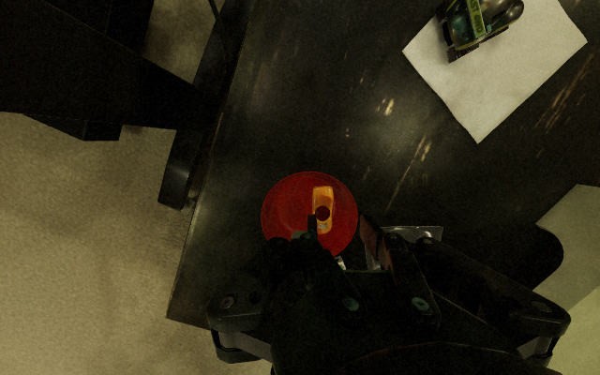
distance camera to the spot at [129, 337]: 78.9 centimetres
the small yellow car at [319, 194] camera depth: 25.1 centimetres
the cord at [226, 56] or the spot at [264, 276] in front: the spot at [264, 276]
the spot at [440, 179] depth from viewpoint: 26.9 centimetres
larger camera distance the spot at [578, 187] or the spot at [116, 224]: the spot at [116, 224]
